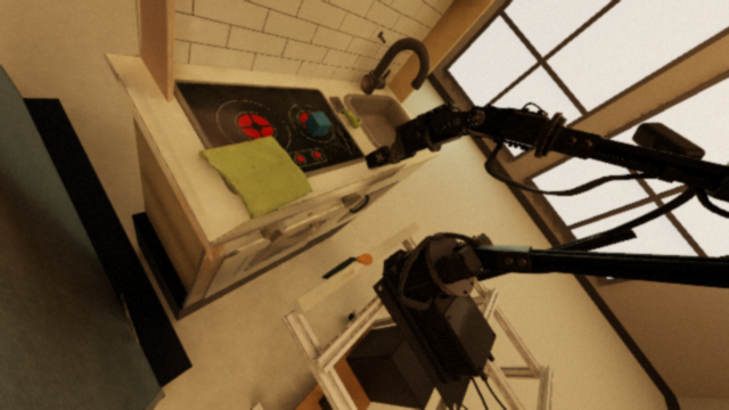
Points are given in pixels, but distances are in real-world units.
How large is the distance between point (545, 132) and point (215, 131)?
39.8 centimetres

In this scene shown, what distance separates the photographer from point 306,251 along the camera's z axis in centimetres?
108.1

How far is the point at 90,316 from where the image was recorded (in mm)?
387

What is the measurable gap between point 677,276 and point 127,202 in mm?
1212

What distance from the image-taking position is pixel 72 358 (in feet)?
0.866

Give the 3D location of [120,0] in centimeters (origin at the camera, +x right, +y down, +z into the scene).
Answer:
(-116.3, -97.3, 113.9)

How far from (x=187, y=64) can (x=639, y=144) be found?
2.164 feet

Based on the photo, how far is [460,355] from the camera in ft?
1.134

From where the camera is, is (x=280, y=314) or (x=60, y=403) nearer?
(x=60, y=403)

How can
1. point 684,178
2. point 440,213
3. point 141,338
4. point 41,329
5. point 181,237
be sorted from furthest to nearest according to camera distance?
point 440,213, point 141,338, point 181,237, point 41,329, point 684,178

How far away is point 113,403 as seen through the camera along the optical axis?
1.012 ft

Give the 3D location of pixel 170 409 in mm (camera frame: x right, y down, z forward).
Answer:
(-517, 544, 637)

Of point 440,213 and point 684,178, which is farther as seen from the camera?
point 440,213

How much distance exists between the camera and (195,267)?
446 mm

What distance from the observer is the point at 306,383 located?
842mm

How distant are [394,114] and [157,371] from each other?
991 mm

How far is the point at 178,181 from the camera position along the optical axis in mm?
278
